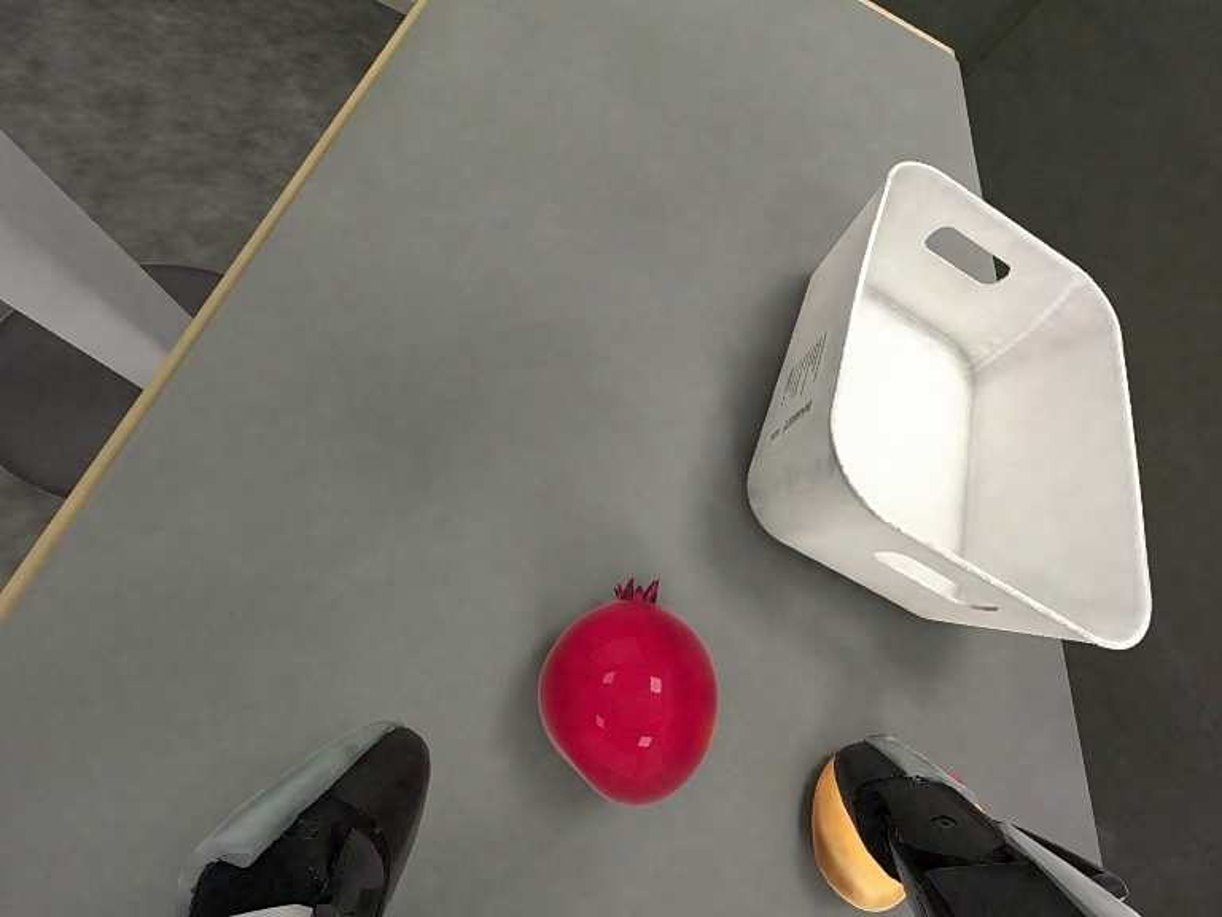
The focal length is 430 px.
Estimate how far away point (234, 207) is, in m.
1.047
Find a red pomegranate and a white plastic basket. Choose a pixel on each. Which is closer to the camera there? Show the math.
Red pomegranate: at (626, 731), depth ≈ 15.3 cm
White plastic basket: at (1003, 502), depth ≈ 30.6 cm
Compare the depths: 15.3 < 30.6
Answer: red pomegranate
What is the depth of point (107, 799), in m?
0.162
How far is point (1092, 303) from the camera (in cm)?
31.4
